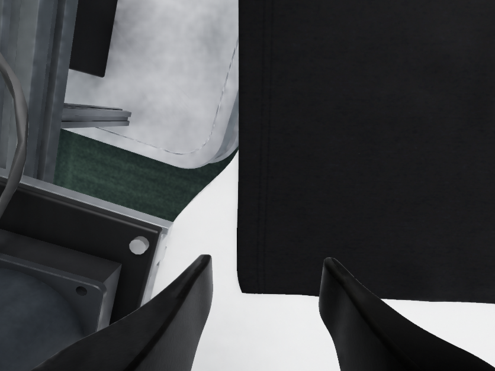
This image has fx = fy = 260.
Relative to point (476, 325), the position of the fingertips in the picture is higher.
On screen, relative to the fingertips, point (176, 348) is lower.
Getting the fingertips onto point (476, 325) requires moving 17.2 cm right, 9.5 cm down and 6.4 cm forward.
